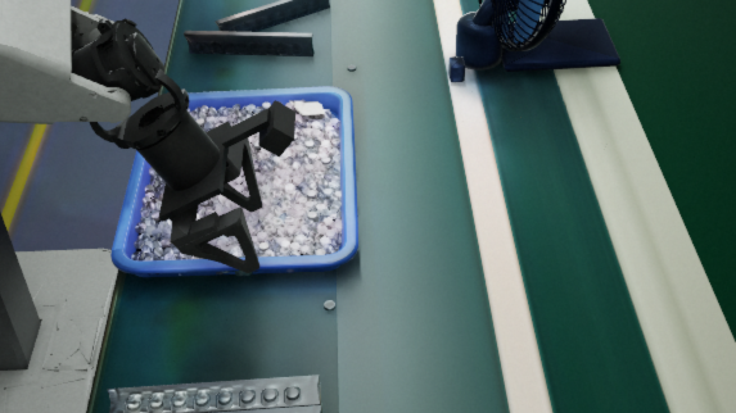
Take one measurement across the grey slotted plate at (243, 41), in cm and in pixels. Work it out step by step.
True span ≈ 18.5 cm
Edges: (187, 42), (313, 44)
Apparent span = √((313 - 187)² + (44 - 42)²) = 126 px
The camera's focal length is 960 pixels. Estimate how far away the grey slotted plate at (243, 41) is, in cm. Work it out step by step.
Distance from the camera = focal length × true span / apparent span = 960 × 18.5 / 126 = 141.0 cm
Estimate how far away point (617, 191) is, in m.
1.122
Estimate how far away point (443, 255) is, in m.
1.061
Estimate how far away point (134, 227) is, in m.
1.090
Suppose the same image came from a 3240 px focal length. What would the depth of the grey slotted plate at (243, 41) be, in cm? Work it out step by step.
Distance from the camera = focal length × true span / apparent span = 3240 × 18.5 / 126 = 475.7 cm
